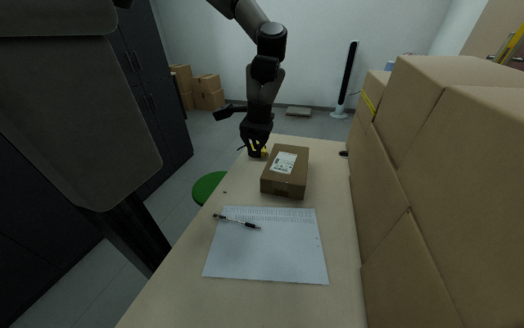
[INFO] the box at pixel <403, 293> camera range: 10.2 in
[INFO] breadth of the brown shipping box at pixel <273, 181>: 5.9 in
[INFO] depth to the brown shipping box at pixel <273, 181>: 22.8 in
